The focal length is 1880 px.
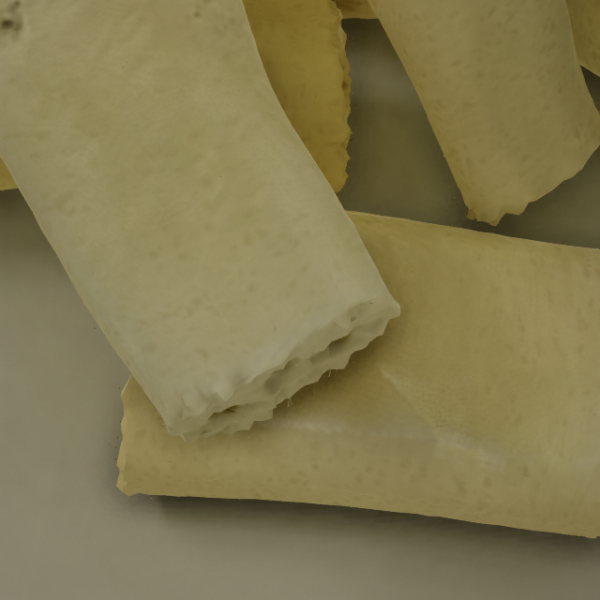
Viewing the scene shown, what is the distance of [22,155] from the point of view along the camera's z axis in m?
0.43

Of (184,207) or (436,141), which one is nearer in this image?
(184,207)

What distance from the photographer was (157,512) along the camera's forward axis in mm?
501

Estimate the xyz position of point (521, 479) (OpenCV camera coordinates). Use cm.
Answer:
(5.4, 4.4, 45.7)

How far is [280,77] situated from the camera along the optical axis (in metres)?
0.49

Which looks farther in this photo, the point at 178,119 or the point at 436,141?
the point at 436,141

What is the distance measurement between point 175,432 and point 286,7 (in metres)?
0.13

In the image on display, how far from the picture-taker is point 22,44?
0.44 meters

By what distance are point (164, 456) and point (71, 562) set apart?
1.76 inches

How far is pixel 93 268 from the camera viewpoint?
43.1 cm

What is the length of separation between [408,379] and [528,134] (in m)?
0.08

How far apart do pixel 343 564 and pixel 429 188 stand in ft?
0.39

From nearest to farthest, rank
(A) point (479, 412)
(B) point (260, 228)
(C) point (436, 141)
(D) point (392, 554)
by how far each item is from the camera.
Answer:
(B) point (260, 228) → (A) point (479, 412) → (D) point (392, 554) → (C) point (436, 141)

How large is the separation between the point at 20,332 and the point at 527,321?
146 mm

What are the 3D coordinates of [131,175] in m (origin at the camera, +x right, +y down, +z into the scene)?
(-0.038, -0.028, 0.430)

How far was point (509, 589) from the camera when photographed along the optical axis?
487 millimetres

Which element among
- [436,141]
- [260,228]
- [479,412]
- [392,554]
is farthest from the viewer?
[436,141]

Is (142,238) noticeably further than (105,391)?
No

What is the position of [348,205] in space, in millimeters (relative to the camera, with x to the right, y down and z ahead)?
(14, -27, 543)

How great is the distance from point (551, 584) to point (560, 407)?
5.3 cm

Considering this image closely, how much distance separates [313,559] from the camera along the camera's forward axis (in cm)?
49.3

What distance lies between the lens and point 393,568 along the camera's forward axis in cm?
49.1

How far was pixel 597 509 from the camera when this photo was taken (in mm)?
461
